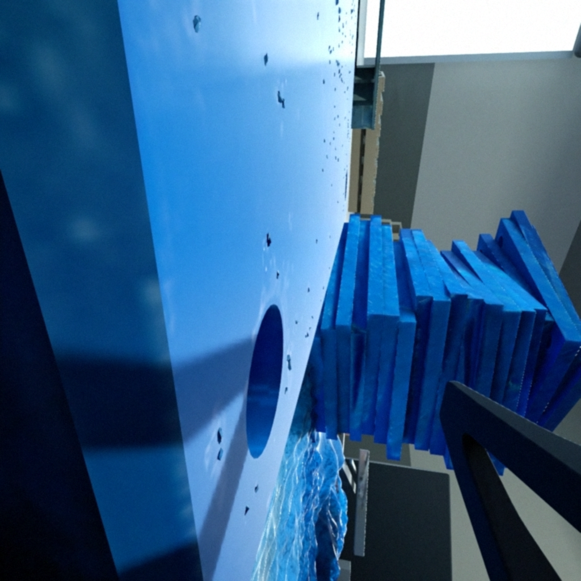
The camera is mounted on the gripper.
is the spot at [498, 229] further away than 60 inches from cam
Answer yes or no.
No.
Looking at this photo, what's the depth of the spot at [225, 488]? Roughly is fine. Don't use digits.
Three inches.
Which one is more distant from the lens: the spot at [237, 399] or the spot at [521, 241]?
The spot at [521, 241].
Quick sanity check: the spot at [253, 462] more than 7 inches out from the camera? Answer yes or no.
No.
What's the distance from my viewpoint to the spot at [347, 279]? Roughly is fine. Don't use digits.
Thirty-four inches.
Camera distance of the spot at [12, 30]? Roughly is fine. Don't use digits.
One inch.
